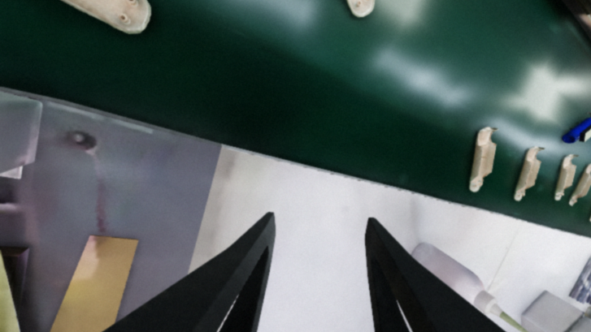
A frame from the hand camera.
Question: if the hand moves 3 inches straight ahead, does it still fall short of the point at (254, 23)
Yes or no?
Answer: yes

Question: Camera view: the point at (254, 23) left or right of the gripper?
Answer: left

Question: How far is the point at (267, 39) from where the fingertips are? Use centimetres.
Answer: ~15.3 centimetres

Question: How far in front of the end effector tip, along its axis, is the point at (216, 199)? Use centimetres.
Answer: ~6.2 centimetres

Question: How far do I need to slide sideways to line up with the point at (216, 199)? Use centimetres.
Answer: 8.5 centimetres left

